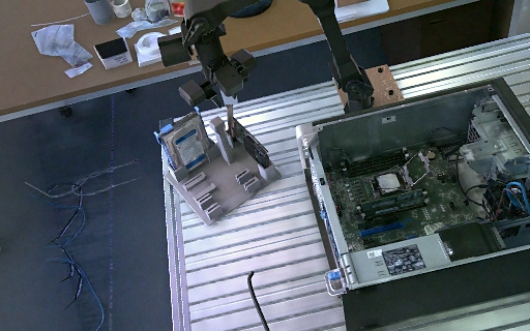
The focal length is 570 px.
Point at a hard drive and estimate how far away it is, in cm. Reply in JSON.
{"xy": [182, 151], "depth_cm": 138.5}
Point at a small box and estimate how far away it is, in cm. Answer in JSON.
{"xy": [119, 49], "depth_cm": 192.2}
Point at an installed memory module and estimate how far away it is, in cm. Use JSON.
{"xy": [409, 204], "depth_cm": 122.6}
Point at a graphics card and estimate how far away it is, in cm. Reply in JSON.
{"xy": [260, 153], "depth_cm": 136.7}
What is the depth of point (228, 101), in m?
2.057
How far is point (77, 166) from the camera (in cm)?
273.9
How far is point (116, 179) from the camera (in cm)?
263.8
